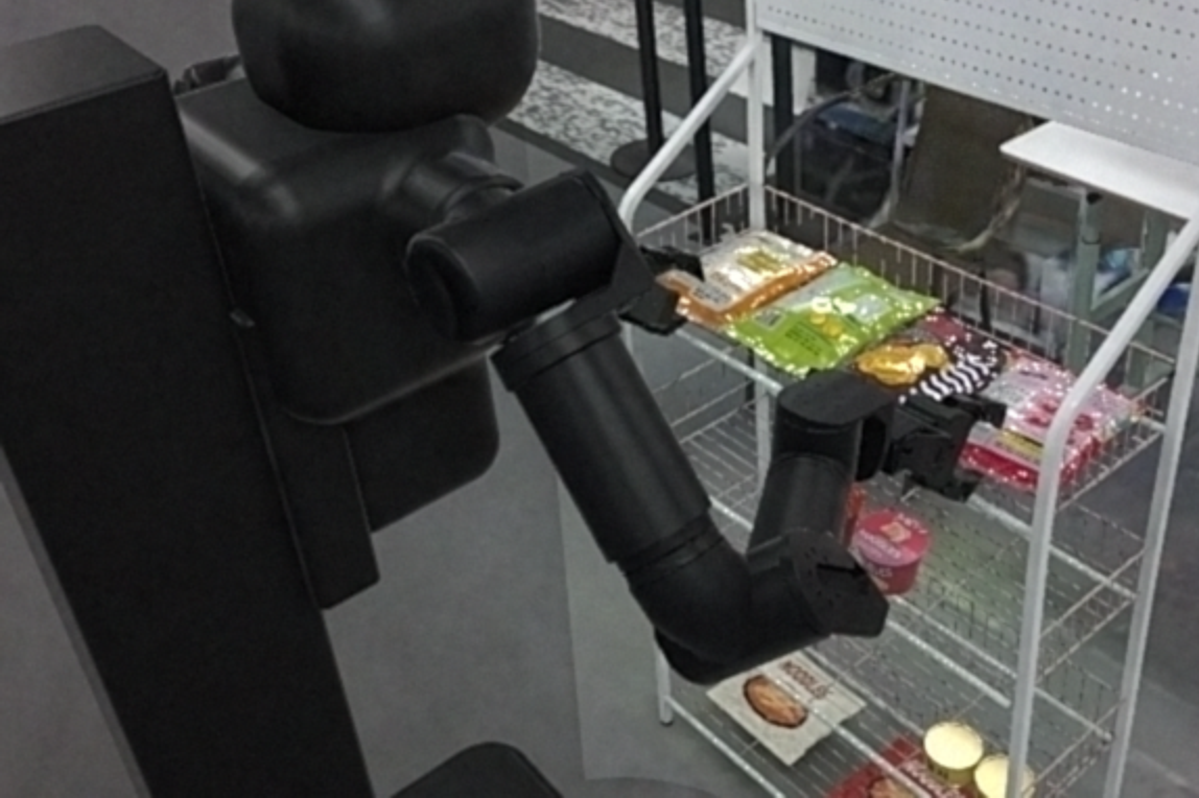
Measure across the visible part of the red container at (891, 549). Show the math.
Physical size ~ 10.5 cm
Endpoints: (891, 512), (891, 595)
Size in pixels = 595 - 512 = 83 px
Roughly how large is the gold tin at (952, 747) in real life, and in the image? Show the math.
Physical size ~ 8.4 cm
Endpoints: (952, 722), (952, 787)
Size in pixels = 787 - 722 = 65 px
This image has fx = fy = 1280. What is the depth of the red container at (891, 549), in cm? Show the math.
Depth = focal length * physical size / size in pixels = 1280 * 10.5 / 83 = 161.9 cm
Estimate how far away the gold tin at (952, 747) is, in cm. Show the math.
Depth = focal length * physical size / size in pixels = 1280 * 8.4 / 65 = 165.4 cm
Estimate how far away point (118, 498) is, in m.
0.941
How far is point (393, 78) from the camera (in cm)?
92.1
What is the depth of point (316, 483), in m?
1.026
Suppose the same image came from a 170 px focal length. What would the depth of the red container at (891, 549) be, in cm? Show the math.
Depth = focal length * physical size / size in pixels = 170 * 10.5 / 83 = 21.5 cm
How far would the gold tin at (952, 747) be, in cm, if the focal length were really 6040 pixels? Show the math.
Depth = focal length * physical size / size in pixels = 6040 * 8.4 / 65 = 780.6 cm
